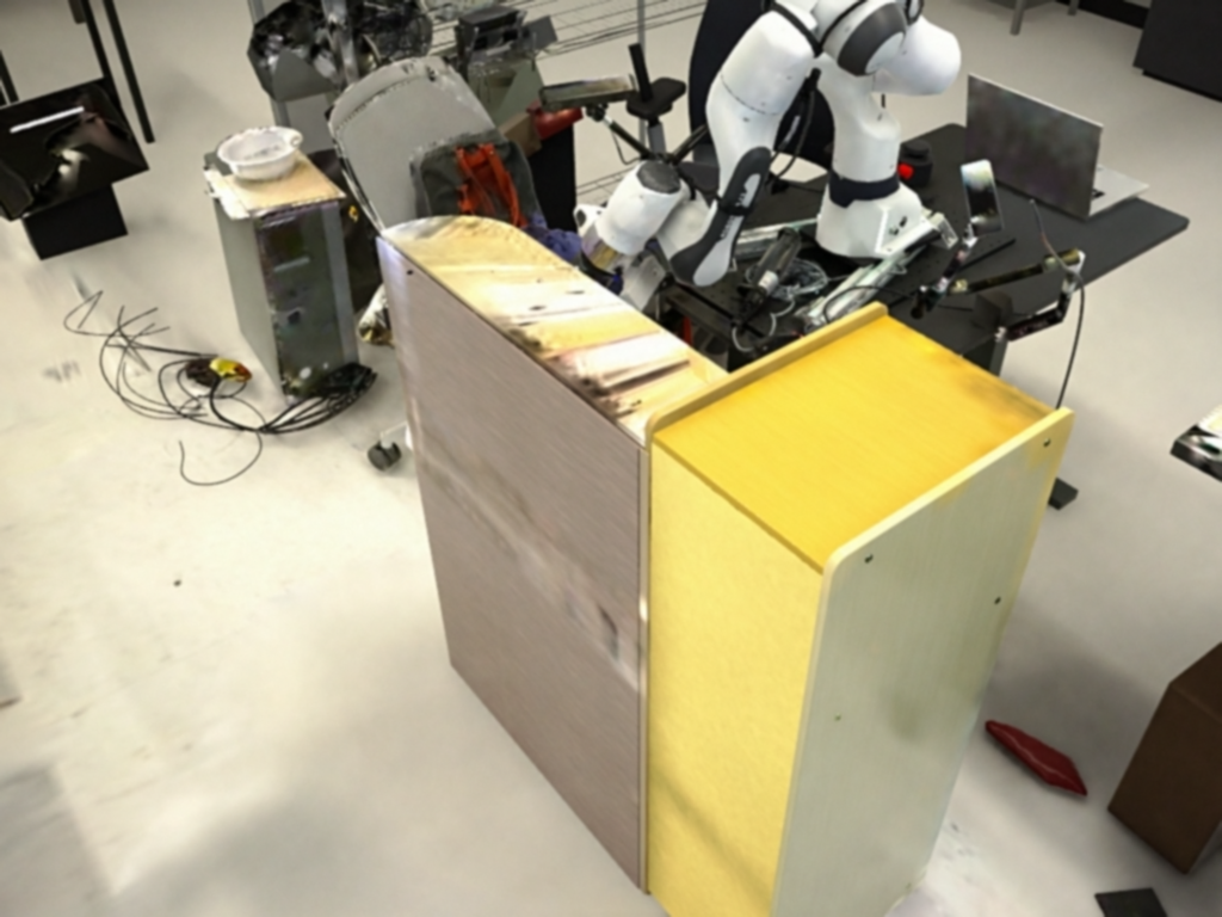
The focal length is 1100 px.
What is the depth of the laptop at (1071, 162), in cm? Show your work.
Physical size ≈ 38.9 cm
Edges: (966, 114), (1141, 194)
Apparent size = √((1141 − 966)² + (194 − 114)²) = 192 px
Distance = focal length × physical size / apparent size = 1100 × 38.9 / 192 = 222.9 cm
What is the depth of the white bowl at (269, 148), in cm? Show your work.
Physical size ≈ 19.5 cm
Edges: (219, 159), (299, 146)
Apparent size = √((299 − 219)² + (159 − 146)²) = 81 px
Distance = focal length × physical size / apparent size = 1100 × 19.5 / 81 = 264.8 cm
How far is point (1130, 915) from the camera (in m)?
1.82
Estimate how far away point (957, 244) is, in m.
2.10
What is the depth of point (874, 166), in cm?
188.6
